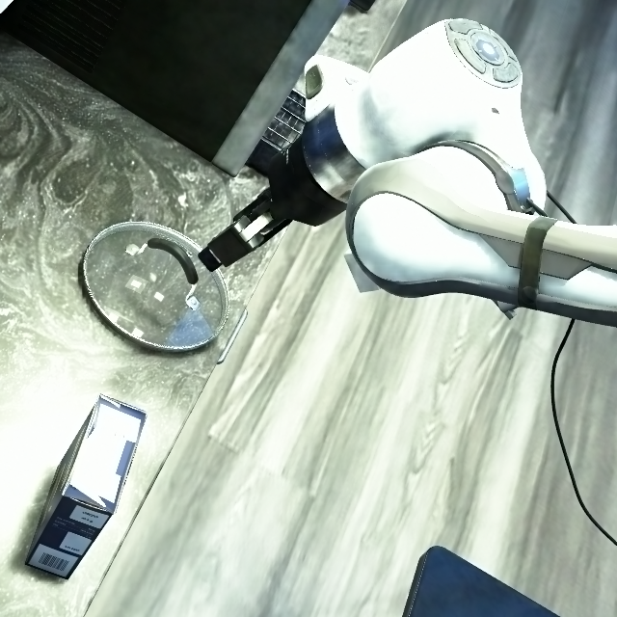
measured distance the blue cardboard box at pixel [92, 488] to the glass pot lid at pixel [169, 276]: 0.4 m
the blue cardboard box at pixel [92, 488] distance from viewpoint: 1.1 m
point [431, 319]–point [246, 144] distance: 1.5 m
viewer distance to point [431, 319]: 3.0 m
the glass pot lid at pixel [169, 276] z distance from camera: 1.4 m
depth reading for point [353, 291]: 2.9 m
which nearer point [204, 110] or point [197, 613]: point [204, 110]
